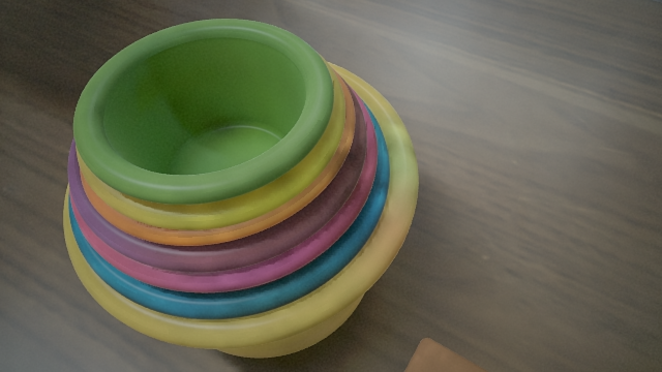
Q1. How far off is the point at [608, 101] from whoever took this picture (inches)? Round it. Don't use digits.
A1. Eight inches.

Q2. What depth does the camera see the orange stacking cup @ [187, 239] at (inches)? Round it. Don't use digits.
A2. Four inches.

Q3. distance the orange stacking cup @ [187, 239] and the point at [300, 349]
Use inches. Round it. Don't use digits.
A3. Three inches.

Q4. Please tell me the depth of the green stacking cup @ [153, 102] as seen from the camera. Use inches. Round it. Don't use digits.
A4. Five inches.

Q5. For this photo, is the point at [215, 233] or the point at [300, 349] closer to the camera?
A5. The point at [215, 233].

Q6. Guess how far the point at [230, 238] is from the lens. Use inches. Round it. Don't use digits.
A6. Four inches.

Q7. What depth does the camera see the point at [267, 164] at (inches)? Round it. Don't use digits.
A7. Four inches.

